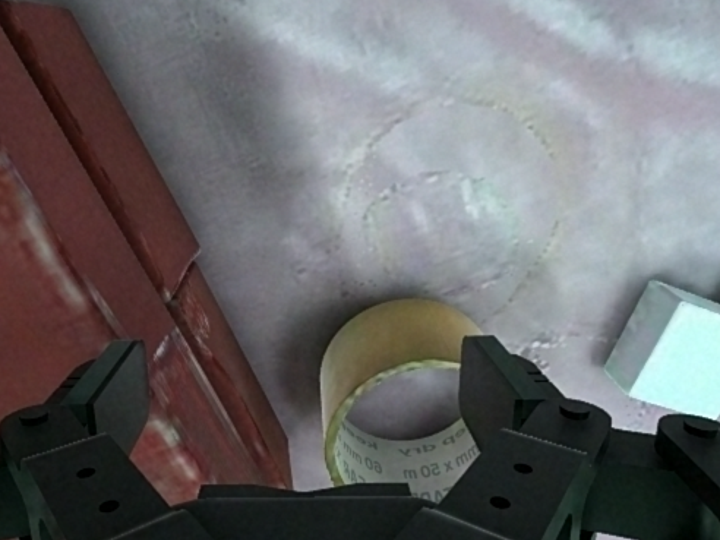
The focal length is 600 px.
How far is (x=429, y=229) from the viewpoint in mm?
282

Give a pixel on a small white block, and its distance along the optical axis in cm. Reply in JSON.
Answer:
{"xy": [691, 349], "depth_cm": 28.7}

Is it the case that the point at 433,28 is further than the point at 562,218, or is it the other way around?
the point at 562,218

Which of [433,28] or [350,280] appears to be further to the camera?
[350,280]

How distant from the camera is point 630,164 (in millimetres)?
280

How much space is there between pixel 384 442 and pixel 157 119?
0.648ft

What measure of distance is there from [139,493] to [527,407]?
73 millimetres

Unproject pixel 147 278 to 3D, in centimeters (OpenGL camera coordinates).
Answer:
(-7.9, -0.3, -21.4)

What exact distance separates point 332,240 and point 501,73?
0.101 m

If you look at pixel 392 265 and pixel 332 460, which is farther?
pixel 392 265

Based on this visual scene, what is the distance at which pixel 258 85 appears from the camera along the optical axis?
0.251 meters

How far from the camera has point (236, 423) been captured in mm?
253

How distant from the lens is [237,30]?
0.242m

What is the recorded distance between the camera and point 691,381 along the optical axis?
0.962 feet

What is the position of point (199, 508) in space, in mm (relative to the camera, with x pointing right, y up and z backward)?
(-22, -33, -80)

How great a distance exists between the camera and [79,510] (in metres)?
0.070

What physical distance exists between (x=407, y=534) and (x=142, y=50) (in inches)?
9.18

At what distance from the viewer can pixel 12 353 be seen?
166 mm
